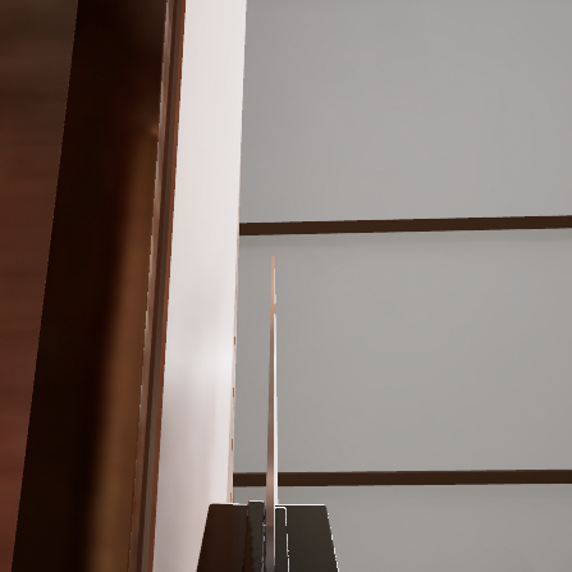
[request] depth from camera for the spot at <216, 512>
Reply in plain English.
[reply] Looks like 0.109 meters.
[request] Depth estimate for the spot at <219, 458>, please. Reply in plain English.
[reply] Close to 0.242 meters.
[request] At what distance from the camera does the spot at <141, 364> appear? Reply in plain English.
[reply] Somewhere near 0.156 meters.
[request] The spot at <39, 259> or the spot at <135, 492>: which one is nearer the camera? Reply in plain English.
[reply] The nearer one is the spot at <135, 492>.
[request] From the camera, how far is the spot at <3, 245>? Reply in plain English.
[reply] I'd estimate 0.371 meters.
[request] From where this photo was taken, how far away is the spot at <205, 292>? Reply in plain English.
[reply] Its depth is about 0.217 meters.
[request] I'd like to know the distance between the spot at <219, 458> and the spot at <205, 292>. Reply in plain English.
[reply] Looks like 0.049 meters.
